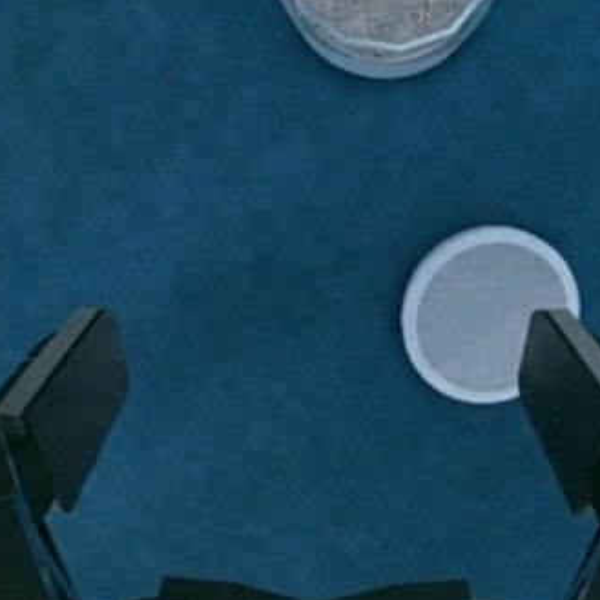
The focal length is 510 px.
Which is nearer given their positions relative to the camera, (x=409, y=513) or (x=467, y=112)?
(x=467, y=112)

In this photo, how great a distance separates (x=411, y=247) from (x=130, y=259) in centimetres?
9.6

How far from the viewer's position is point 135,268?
173 mm

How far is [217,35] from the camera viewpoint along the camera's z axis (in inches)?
5.79

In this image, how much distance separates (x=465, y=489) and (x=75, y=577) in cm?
20.6

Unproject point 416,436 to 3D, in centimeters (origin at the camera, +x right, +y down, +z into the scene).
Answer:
(4.2, 5.0, 17.8)

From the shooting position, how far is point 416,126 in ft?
0.485

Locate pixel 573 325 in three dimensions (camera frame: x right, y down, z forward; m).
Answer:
(0.051, 0.005, 0.086)

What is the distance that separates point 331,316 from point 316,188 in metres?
0.042

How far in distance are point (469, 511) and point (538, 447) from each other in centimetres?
3.9

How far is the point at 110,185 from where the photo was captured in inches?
6.53

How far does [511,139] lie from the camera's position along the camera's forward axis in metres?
0.145

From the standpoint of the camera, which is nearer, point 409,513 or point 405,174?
point 405,174

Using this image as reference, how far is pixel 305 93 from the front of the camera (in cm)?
14.9

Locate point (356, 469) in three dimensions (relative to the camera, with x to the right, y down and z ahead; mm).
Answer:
(21, 64, 186)

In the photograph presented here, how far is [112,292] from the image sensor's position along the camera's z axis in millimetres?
177

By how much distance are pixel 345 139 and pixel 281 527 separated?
0.503 ft

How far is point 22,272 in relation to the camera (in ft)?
0.592

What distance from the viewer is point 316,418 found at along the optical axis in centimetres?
18.1

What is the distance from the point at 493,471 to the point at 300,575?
97mm
